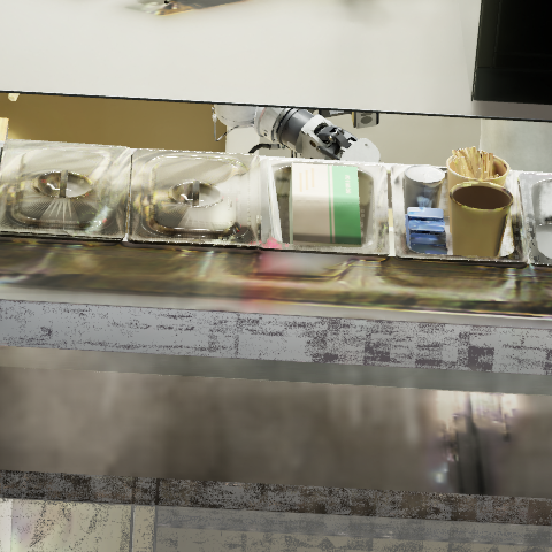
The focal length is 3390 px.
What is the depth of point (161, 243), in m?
4.258
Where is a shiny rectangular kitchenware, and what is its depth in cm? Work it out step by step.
Location: (166, 177)
Edges: (131, 194), (260, 200)
Apparent size = √((260 − 131)² + (200 − 194)²) = 129 px
Real size ≈ 16.8 cm
Distance = focal length × real size ÷ apparent size = 3390 × 16.8 ÷ 129 = 441.5 cm
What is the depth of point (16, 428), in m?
4.310
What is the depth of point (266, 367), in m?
4.494
